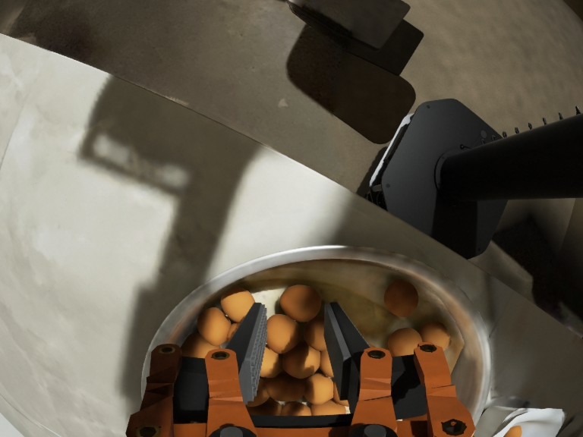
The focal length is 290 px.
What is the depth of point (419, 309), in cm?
21.7
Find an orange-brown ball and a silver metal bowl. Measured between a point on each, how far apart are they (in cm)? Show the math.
Orange-brown ball: at (295, 306), depth ~ 19.2 cm
Silver metal bowl: at (474, 373), depth ~ 18.0 cm
Offset in the image plane ~ 15.8 cm
Depth offset = 19.2 - 18.0 = 1.2 cm
Distance = sqrt(offset in the image plane**2 + depth offset**2) = sqrt(15.8**2 + 1.2**2) = 15.8 cm
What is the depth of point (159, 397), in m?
0.063
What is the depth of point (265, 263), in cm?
16.5
